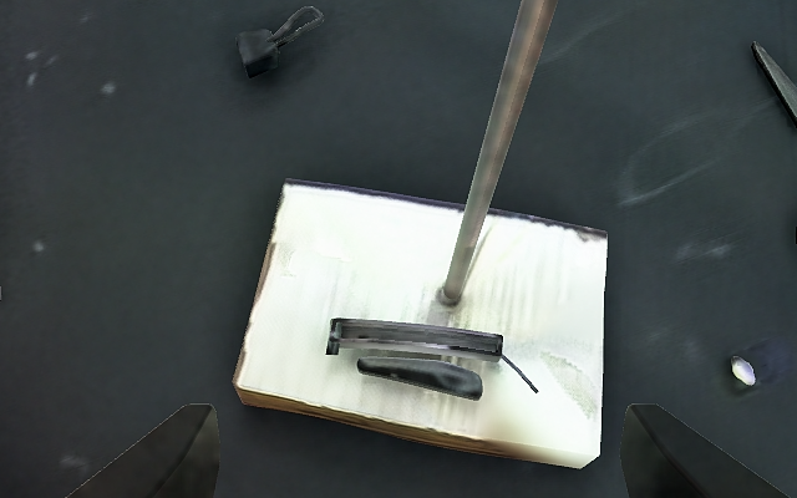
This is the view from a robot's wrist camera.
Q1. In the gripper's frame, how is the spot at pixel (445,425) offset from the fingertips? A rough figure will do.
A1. right by 1 cm, down by 5 cm, forward by 7 cm

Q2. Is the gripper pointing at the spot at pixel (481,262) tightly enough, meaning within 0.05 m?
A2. yes

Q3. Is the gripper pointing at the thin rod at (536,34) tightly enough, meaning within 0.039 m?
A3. no

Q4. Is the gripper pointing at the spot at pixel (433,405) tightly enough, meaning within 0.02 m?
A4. no

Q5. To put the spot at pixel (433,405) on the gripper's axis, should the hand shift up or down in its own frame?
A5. down

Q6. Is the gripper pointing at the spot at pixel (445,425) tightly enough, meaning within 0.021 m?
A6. no

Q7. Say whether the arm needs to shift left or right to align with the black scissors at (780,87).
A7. right

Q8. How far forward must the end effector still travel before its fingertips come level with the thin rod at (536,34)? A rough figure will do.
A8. approximately 2 cm

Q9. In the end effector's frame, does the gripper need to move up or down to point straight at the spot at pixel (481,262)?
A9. down

